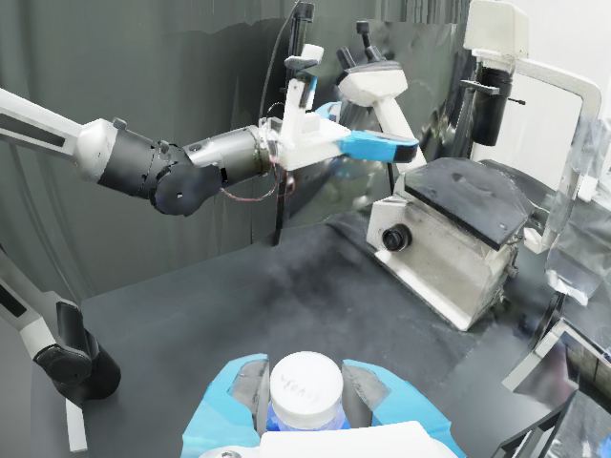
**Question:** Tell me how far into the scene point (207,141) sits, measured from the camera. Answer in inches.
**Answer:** Seen from the camera, point (207,141) lies at a depth of 11.0 in.

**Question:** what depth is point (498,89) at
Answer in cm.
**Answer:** The distance from the camera to point (498,89) is 27.9 cm.

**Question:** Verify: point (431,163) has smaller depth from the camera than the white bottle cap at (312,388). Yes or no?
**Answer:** No.

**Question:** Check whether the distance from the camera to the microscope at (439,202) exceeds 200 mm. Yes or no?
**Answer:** Yes.

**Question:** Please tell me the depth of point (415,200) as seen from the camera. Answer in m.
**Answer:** Point (415,200) has a depth from the camera of 0.474 m.

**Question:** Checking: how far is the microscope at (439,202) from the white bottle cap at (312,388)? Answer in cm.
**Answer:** The real-world distance between the microscope at (439,202) and the white bottle cap at (312,388) is approximately 30.5 cm.

